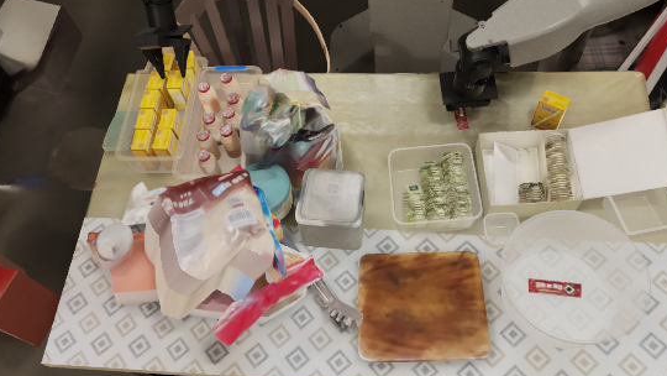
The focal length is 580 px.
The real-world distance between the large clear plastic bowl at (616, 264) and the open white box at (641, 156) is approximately twenty centimetres.
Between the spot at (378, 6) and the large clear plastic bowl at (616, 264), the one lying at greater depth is the spot at (378, 6).
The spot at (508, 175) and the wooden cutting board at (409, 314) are thirty-four centimetres apart.
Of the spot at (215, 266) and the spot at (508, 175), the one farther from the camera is the spot at (508, 175).
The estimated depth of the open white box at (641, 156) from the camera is one hundred three centimetres.
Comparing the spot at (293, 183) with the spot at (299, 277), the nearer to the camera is the spot at (299, 277).
